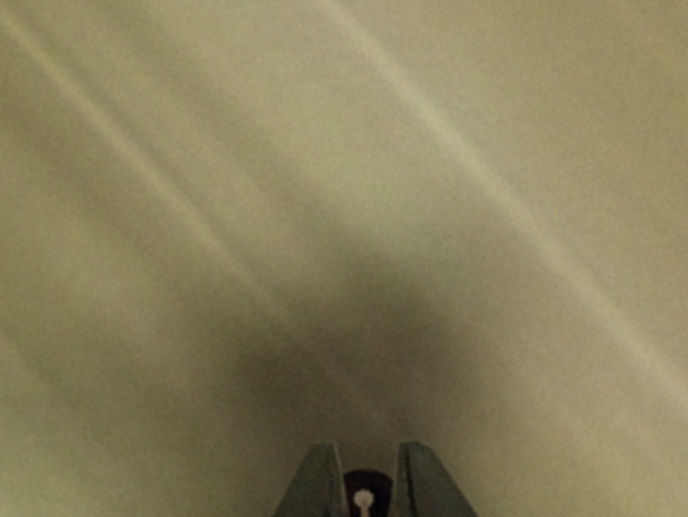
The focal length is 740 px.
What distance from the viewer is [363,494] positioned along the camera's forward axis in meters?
0.099

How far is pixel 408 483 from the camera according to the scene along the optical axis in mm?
85

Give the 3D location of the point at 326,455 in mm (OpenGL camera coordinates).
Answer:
(-2, -25, -92)

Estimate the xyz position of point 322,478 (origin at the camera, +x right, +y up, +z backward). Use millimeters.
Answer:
(-2, -26, -85)

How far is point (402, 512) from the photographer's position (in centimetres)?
7.7

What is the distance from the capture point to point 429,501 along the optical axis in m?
0.080

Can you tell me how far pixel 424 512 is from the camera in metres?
0.077

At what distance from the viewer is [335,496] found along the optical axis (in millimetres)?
80

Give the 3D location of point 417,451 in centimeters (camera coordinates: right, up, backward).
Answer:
(0.9, -2.5, -9.3)

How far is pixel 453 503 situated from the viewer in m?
0.079

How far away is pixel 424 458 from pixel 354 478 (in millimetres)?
12

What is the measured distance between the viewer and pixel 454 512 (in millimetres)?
77

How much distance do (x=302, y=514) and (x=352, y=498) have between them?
0.080 feet

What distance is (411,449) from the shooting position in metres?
0.093
